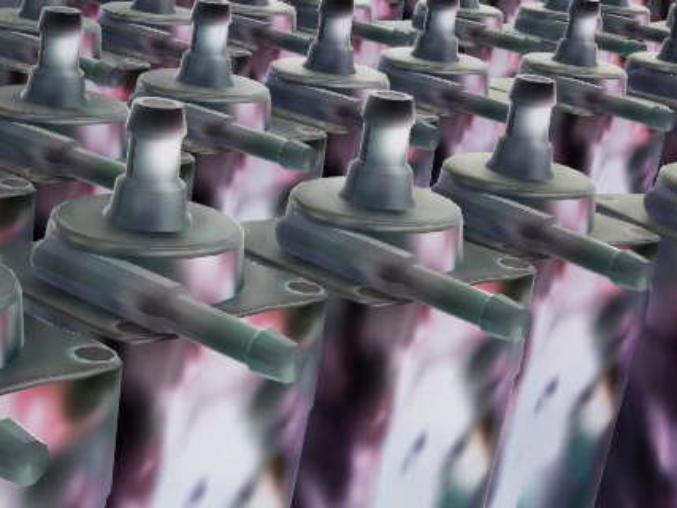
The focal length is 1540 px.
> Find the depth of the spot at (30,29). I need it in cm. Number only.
37.3
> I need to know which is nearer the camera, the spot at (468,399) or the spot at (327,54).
spot at (468,399)
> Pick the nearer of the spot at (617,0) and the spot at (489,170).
spot at (489,170)
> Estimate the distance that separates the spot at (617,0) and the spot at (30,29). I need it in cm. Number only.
26.6
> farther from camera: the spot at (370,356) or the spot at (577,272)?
spot at (577,272)
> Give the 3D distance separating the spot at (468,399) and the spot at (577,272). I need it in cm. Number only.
3.6
